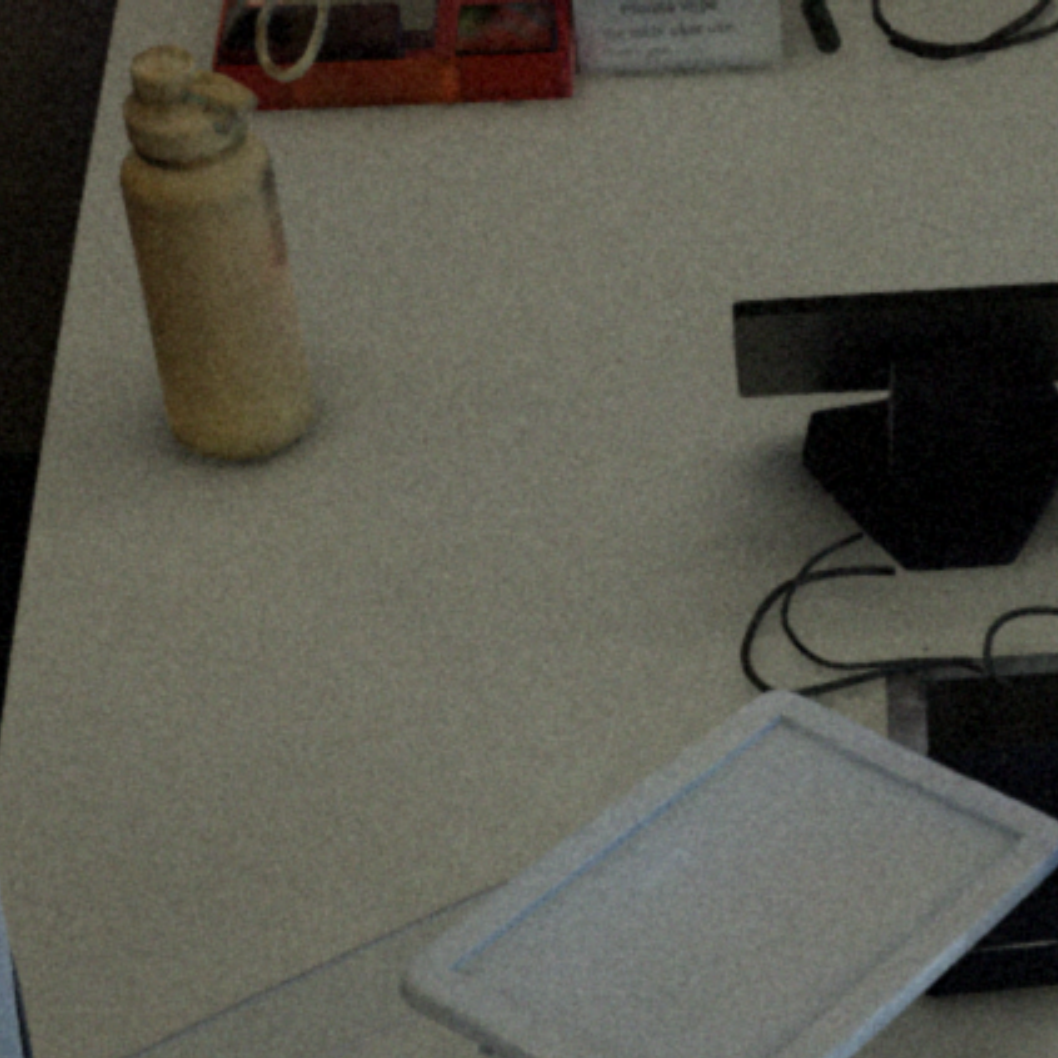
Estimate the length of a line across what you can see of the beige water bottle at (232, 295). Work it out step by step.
Real size ~ 8.8 cm
Edge pixels: (148, 310), (292, 285)
Apparent size = sqrt((292 - 148)**2 + (310 - 285)**2) = 146 px
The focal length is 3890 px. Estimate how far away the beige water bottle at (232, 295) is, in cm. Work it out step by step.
Depth = focal length * real size / apparent size = 3890 * 8.8 / 146 = 234.5 cm
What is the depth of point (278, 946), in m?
2.124
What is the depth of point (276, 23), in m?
2.717
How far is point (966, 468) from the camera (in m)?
2.374
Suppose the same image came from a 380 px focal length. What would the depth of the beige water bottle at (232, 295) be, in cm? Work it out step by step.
Depth = focal length * real size / apparent size = 380 * 8.8 / 146 = 22.9 cm
